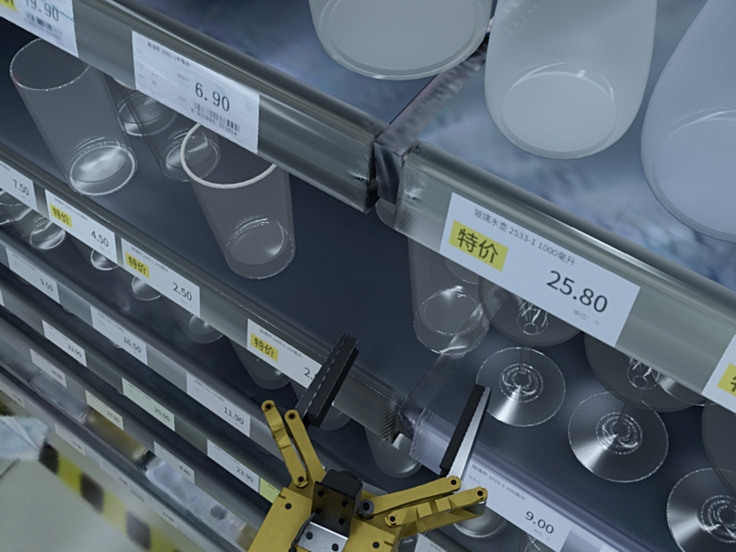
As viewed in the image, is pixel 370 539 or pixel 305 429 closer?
pixel 370 539

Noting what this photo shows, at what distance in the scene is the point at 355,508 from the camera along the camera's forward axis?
544 millimetres

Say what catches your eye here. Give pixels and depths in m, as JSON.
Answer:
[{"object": "glass", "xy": [57, 88], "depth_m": 0.698}]

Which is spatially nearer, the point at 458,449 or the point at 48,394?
the point at 458,449

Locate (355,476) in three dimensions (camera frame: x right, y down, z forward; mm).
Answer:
(-8, 127, 550)

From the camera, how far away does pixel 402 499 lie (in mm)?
563

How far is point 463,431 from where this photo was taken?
59.4 cm

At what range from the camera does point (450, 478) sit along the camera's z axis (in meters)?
0.570

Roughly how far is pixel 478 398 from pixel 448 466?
55 millimetres

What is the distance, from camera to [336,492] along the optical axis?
1.736ft

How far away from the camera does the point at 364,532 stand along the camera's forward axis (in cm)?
54.8

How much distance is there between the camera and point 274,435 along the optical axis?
24.54 inches

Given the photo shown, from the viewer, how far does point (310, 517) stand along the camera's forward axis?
546mm

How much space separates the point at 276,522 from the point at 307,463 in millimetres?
45

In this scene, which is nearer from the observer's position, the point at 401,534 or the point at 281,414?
the point at 401,534

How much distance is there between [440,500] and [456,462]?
31mm

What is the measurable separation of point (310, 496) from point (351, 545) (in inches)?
1.81

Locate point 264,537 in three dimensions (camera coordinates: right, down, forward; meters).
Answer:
(-0.065, 0.165, 0.549)
